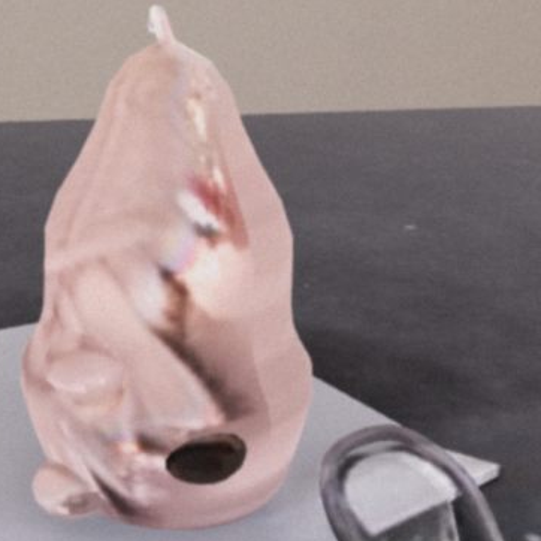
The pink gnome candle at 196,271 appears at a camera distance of 19.5 cm.
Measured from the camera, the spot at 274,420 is 21.0 cm away.
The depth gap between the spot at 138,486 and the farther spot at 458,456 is 4.4 cm.
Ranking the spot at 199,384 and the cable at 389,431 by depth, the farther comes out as the cable at 389,431.
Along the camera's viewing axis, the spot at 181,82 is 20.0 cm out.
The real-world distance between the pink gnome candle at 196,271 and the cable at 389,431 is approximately 6.4 cm.
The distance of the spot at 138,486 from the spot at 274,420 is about 2.6 cm.
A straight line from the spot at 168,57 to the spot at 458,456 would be 10.6 cm long.
